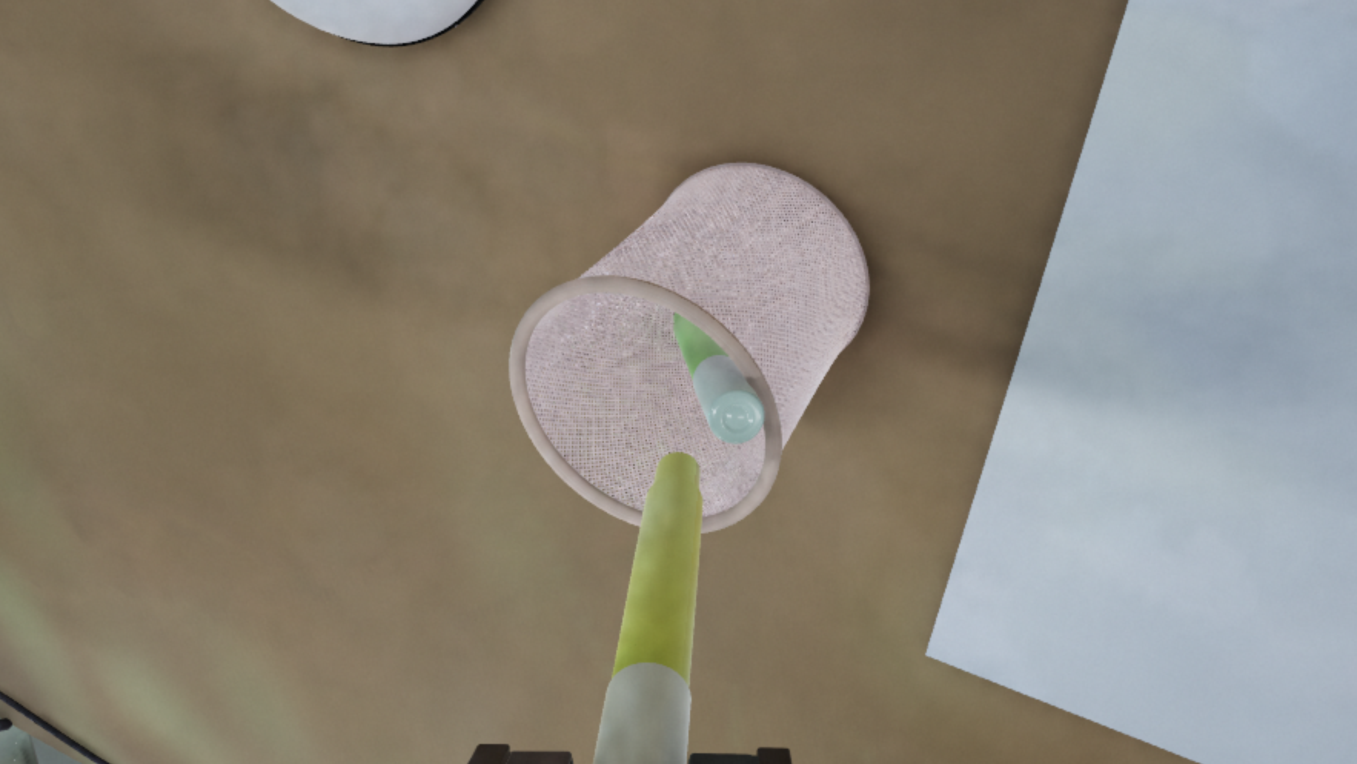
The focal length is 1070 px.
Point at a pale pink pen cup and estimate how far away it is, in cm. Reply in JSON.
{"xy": [766, 280], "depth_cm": 31.6}
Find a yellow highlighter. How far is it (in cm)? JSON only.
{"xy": [658, 568], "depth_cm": 21.9}
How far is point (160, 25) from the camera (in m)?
0.445
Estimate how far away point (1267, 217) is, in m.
0.305
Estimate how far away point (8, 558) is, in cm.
77.4
